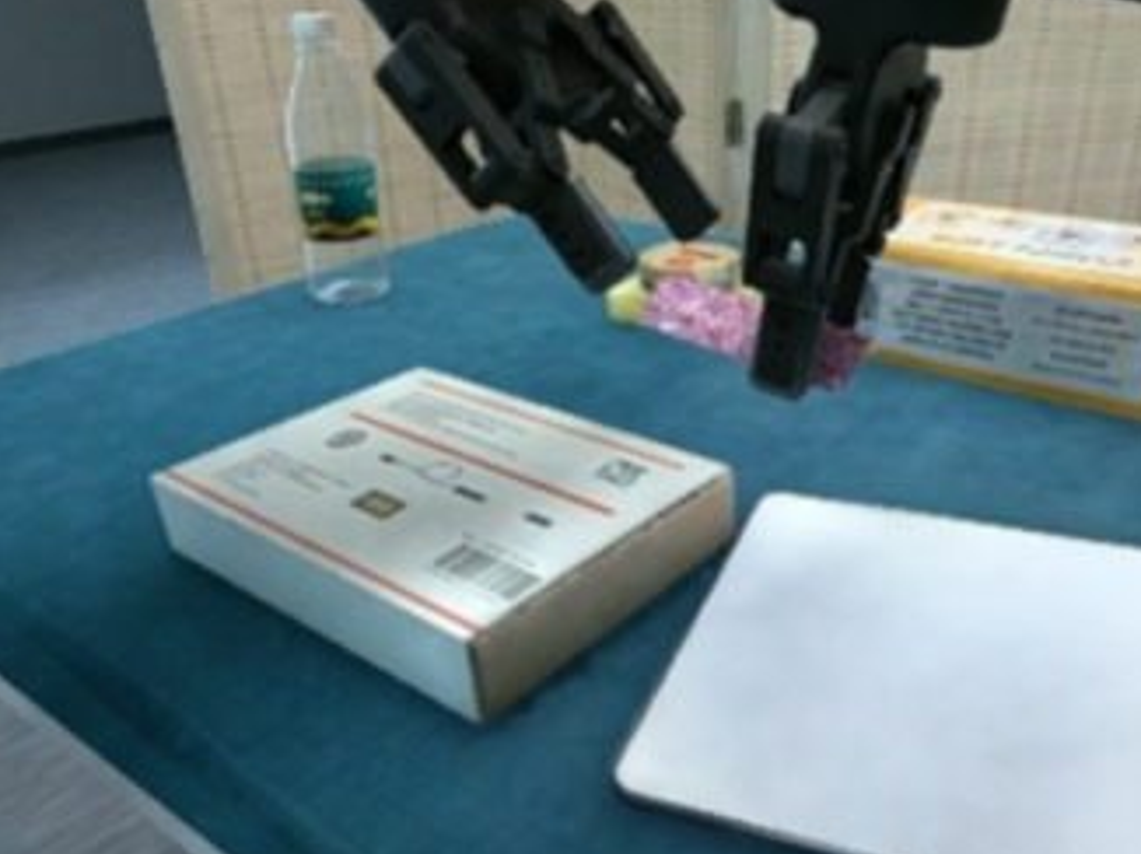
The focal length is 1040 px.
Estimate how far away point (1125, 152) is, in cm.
116.8
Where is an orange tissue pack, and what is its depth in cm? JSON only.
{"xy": [1006, 267], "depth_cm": 62.0}
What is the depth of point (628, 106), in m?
0.417
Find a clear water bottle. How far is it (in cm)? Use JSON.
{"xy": [323, 141], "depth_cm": 75.2}
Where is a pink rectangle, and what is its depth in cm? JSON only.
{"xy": [705, 302], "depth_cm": 39.8}
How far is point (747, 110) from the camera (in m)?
1.113
